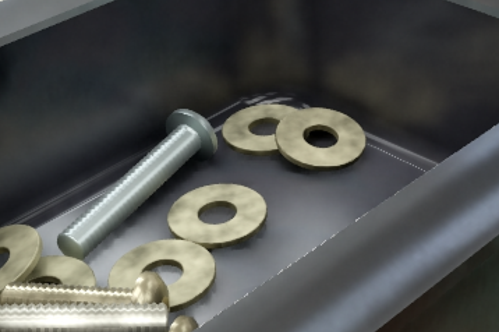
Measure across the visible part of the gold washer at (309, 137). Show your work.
Physical span ≈ 1.7 cm
Endpoints: (276, 132), (365, 147)
Span in pixels = √((365 − 276)² + (147 − 132)²) = 90 px
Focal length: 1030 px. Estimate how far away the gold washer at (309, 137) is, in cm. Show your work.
Distance from the camera = focal length × physical span ÷ span in pixels = 1030 × 1.7 ÷ 90 = 19.5 cm
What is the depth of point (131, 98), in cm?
19.4
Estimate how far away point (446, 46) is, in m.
0.183
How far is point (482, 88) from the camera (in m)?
0.181
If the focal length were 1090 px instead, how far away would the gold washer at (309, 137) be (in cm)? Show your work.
Distance from the camera = focal length × physical span ÷ span in pixels = 1090 × 1.7 ÷ 90 = 20.6 cm
